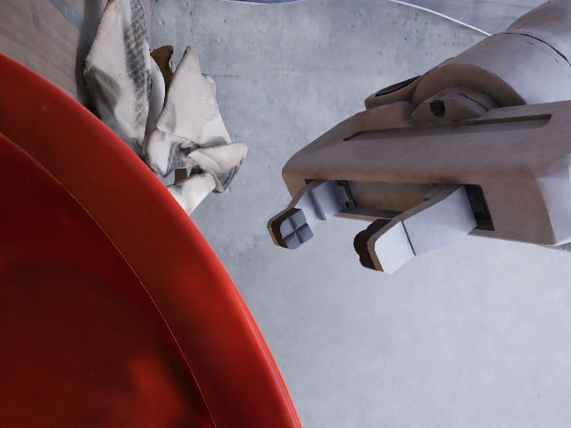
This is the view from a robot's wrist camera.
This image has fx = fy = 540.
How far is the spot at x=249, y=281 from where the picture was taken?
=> 1.095 meters.
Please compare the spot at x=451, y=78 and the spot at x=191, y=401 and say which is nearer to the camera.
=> The spot at x=191, y=401.
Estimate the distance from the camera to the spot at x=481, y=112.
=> 0.282 meters.
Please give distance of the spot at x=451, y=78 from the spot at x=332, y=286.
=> 0.846 meters.
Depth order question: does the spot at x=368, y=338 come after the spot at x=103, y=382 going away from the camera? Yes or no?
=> Yes.
